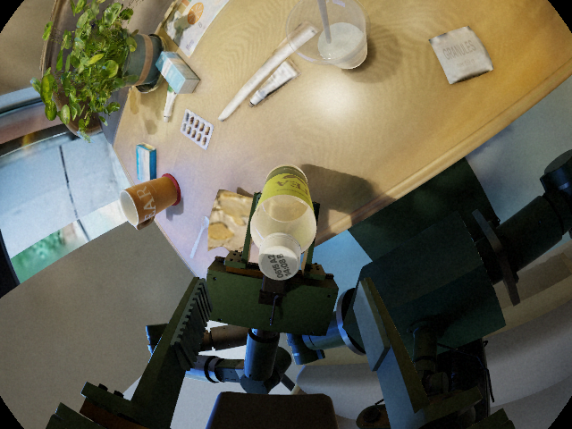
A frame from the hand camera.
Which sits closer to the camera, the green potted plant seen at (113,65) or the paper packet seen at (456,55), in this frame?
The paper packet.
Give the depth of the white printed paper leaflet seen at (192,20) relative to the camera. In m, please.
0.337 metres.
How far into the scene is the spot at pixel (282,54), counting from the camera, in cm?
30.7 centimetres.
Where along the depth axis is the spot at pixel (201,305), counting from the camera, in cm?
11.4 centimetres.
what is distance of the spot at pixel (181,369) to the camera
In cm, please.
8.4 centimetres.
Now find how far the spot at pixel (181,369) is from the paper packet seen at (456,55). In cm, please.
41.2 centimetres.
